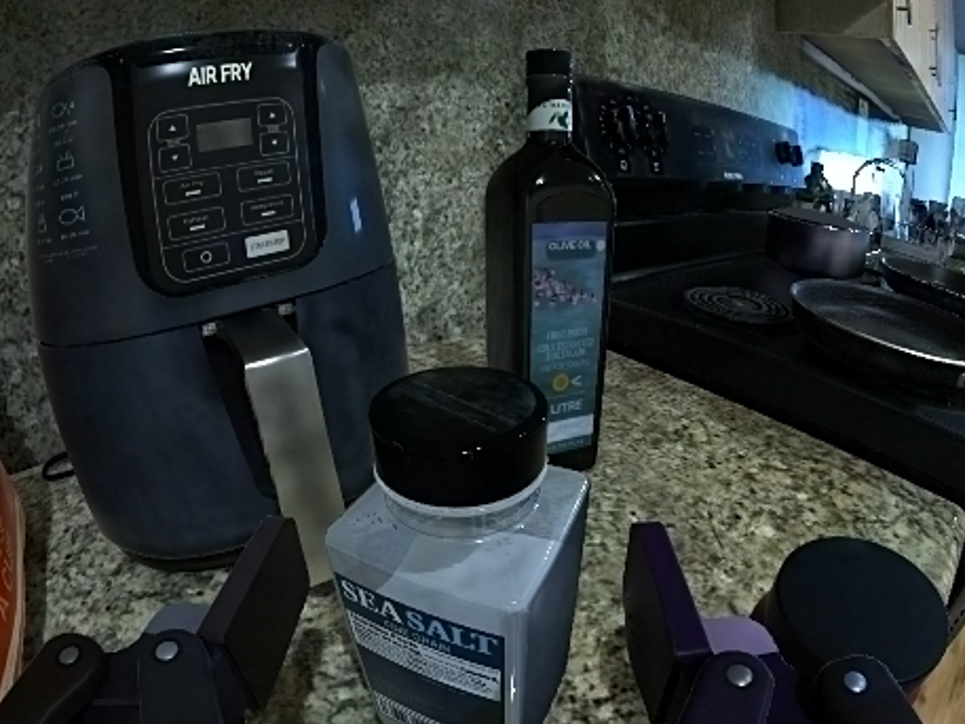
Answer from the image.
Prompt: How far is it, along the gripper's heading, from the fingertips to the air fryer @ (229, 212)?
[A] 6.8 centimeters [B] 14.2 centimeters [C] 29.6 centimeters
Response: B

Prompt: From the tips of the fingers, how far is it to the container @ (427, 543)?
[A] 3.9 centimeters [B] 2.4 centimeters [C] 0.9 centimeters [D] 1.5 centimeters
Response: A

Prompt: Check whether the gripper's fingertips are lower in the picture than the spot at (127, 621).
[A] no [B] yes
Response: A

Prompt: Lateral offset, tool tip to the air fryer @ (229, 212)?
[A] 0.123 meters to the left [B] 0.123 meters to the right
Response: A

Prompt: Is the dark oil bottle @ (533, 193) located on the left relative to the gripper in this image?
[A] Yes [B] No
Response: B

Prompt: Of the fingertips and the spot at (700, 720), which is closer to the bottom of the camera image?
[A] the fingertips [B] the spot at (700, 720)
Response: B

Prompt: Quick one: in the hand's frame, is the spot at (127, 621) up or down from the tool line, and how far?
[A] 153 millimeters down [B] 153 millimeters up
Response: A

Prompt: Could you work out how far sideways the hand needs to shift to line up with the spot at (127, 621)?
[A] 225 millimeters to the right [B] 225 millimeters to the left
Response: B

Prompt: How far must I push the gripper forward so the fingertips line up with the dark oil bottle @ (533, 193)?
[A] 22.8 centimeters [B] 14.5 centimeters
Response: A

